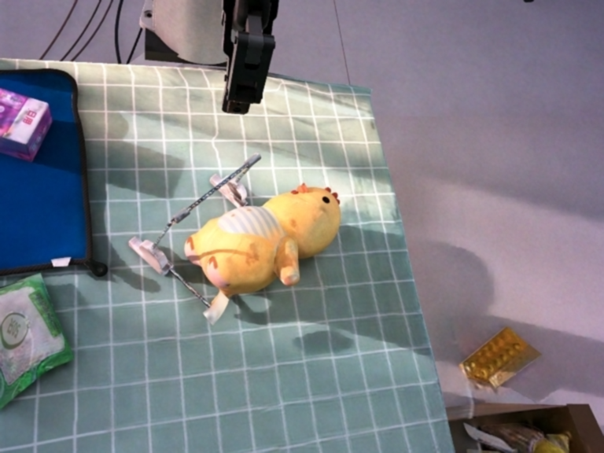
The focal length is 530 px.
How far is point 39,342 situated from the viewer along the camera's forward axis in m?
0.576

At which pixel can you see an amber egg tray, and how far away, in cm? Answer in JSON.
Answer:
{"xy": [499, 364], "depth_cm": 152.6}

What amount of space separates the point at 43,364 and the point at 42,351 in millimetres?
14

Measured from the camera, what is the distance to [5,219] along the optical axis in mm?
641

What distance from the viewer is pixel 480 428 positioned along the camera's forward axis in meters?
1.310

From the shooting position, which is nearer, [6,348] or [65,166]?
[6,348]

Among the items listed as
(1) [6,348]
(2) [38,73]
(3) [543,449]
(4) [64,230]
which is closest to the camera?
(1) [6,348]

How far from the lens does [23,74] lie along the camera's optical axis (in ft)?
2.396

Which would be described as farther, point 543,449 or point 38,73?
point 543,449

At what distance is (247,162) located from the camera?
0.615 meters

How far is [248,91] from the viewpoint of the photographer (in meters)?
0.382

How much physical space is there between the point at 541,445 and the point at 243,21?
128.1cm

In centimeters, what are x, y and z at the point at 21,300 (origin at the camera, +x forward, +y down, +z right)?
(59.1, 8.3, -31.5)

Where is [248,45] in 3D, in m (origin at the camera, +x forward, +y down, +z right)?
(0.343, -0.118, -0.035)

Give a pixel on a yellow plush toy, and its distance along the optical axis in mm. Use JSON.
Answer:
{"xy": [294, 221], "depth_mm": 644}

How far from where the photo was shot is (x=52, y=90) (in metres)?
0.728

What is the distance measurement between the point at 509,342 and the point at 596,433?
0.334m

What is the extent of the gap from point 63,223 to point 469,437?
1.086 meters

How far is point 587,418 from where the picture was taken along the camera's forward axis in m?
1.316
